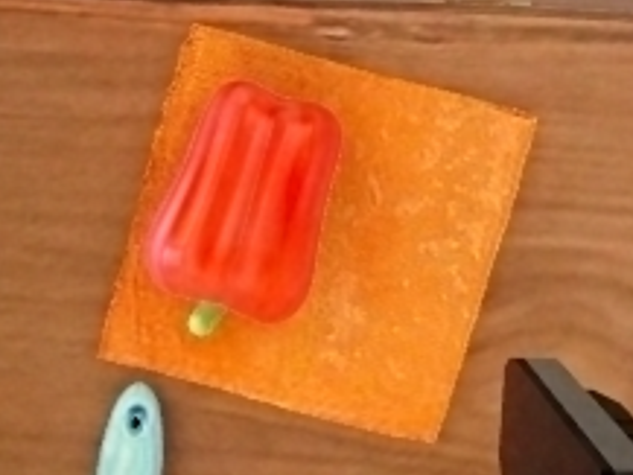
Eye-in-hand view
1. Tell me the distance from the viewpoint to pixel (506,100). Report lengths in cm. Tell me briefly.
The camera sees pixel (506,100) at a depth of 27.5 cm.
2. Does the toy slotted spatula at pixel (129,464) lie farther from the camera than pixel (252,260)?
Yes.
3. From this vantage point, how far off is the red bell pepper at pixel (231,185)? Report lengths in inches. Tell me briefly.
The camera sees the red bell pepper at pixel (231,185) at a depth of 9.0 in.
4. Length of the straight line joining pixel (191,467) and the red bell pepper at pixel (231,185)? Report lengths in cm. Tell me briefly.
The straight-line distance between pixel (191,467) and the red bell pepper at pixel (231,185) is 10.3 cm.
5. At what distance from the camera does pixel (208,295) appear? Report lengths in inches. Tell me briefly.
The camera sees pixel (208,295) at a depth of 9.1 in.
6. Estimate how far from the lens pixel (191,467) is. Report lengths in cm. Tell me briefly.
In camera coordinates, pixel (191,467) has a depth of 28.1 cm.
